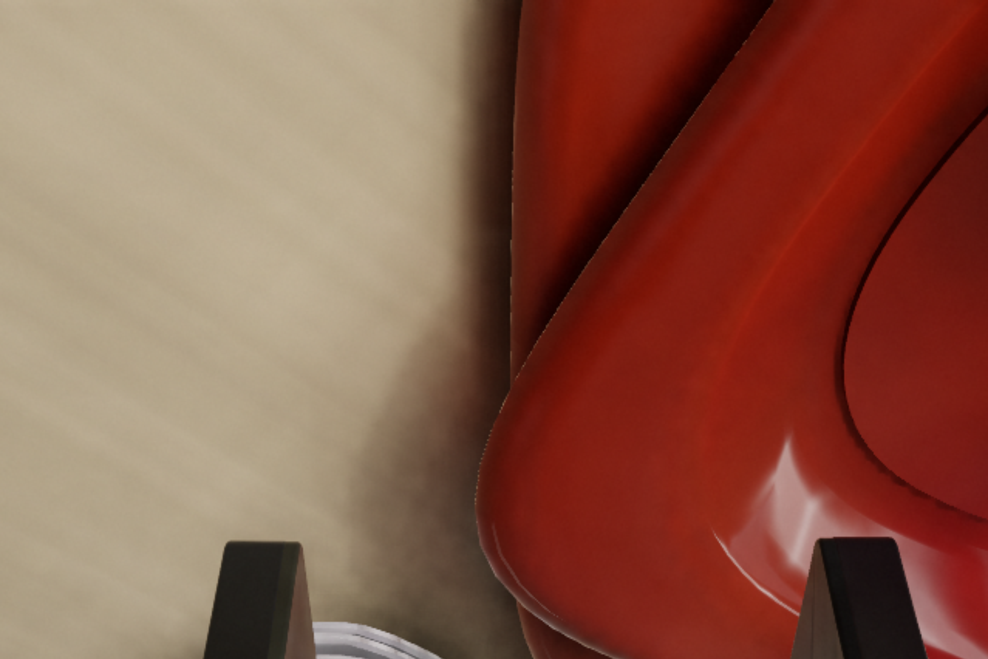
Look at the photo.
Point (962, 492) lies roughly 8.9 cm from the fingertips.
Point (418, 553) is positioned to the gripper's left.
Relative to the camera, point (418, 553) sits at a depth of 20.3 cm.
